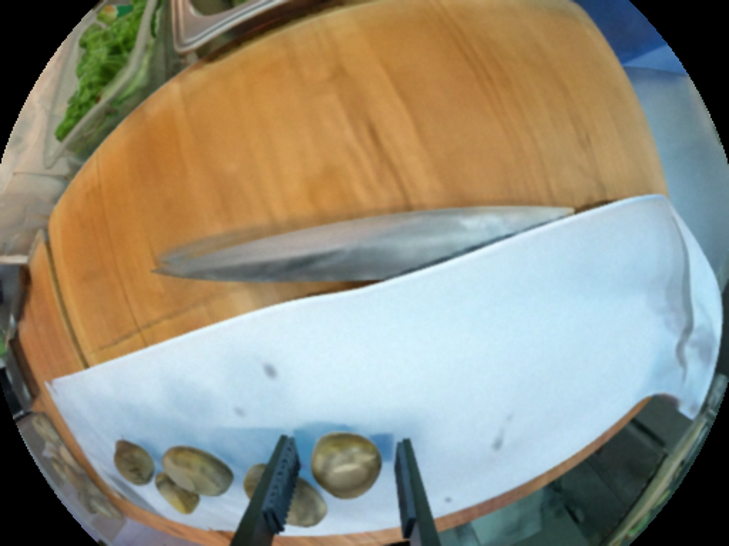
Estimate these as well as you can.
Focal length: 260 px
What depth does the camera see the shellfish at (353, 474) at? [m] Close to 0.098 meters.
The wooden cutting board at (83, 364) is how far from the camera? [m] The depth is 0.116 meters.
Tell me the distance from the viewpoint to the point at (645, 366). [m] 0.119 meters, roughly.
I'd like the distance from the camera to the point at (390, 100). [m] 0.097 meters, roughly.
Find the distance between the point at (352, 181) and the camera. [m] Its depth is about 0.102 meters.
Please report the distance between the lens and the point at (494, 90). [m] 0.095 meters.
